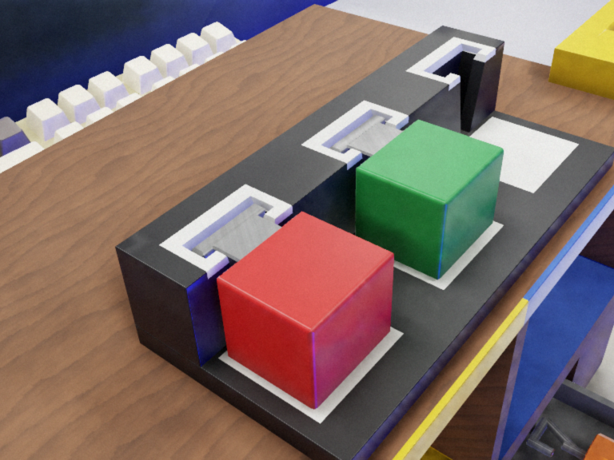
The red block at (293,323) and the green block at (433,183) are 48 mm apart.
Of the red block at (293,323) and the green block at (433,183), the one farther from the camera is the green block.
Of point (62,376) and point (598,390), the one nearer the lens is point (62,376).
Looking at point (353,28) and point (181,228), what sits nearer the lens is point (181,228).
The distance from point (181,228) to point (410,280) is 52 mm.
The camera is separated from point (410,280) by 164 mm.
The photo places point (487,385) at a depth of 186 mm.
